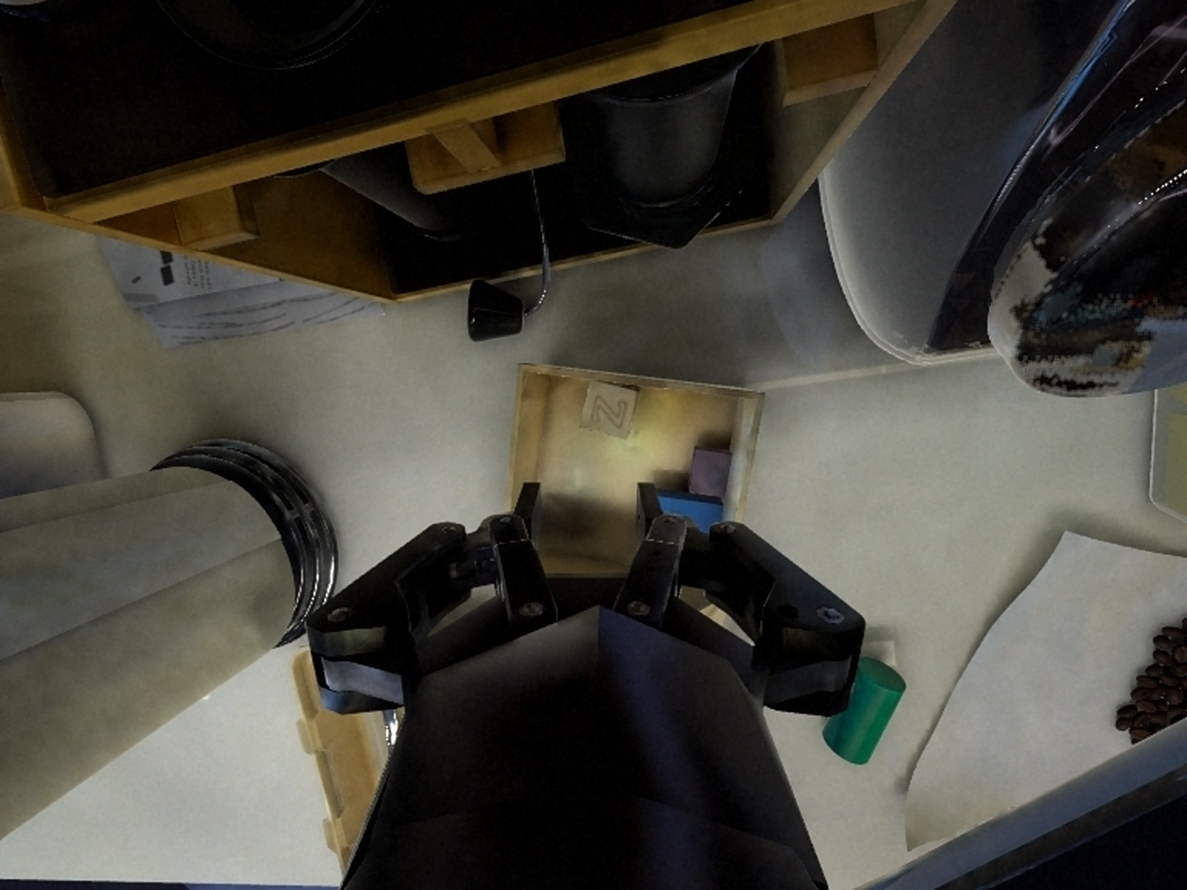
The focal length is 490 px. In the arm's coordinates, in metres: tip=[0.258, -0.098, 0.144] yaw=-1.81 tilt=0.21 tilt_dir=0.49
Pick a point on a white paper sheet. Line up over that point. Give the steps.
White paper sheet: at (1023, 696)
Going straight down, the gripper lands at: (612, 458)
Offset right in the picture: about 0.263 m
Offset up in the picture: about -0.147 m
Picture right, in the arm's axes = (cos(yaw), sin(yaw)) = (cos(-1.81), sin(-1.81)) = (-0.237, -0.972)
Picture up, in the arm's axes = (-sin(yaw), cos(yaw)) = (0.972, -0.237)
Move = offset right * picture right + offset up * picture up = 0.263 * (-0.237, -0.972) + (-0.147) * (0.972, -0.237) = (-0.205, -0.221) m
Target = tip + move = (0.258, -0.098) + (-0.205, -0.221) = (0.053, -0.319) m
Length of the move = sqrt((-0.205)^2 + (-0.221)^2) = 0.301 m
Already lined up (within 0.02 m)? 0.301 >= 0.02, so no
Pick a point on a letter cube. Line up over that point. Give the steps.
Letter cube: at (614, 400)
Going straight down, the gripper lands at: (612, 458)
Offset right in the picture: about 0.004 m
Offset up in the picture: about 0.040 m
Picture right, in the arm's axes = (cos(yaw), sin(yaw)) = (cos(-1.81), sin(-1.81)) = (-0.237, -0.972)
Picture up, in the arm's axes = (-sin(yaw), cos(yaw)) = (0.972, -0.237)
Move = offset right * picture right + offset up * picture up = 0.004 * (-0.237, -0.972) + 0.040 * (0.972, -0.237) = (0.038, -0.013) m
Target = tip + move = (0.258, -0.098) + (0.038, -0.013) = (0.296, -0.111) m
Length of the move = sqrt(0.038^2 + (-0.013)^2) = 0.040 m
Already lined up (within 0.02 m)? 0.040 >= 0.02, so no
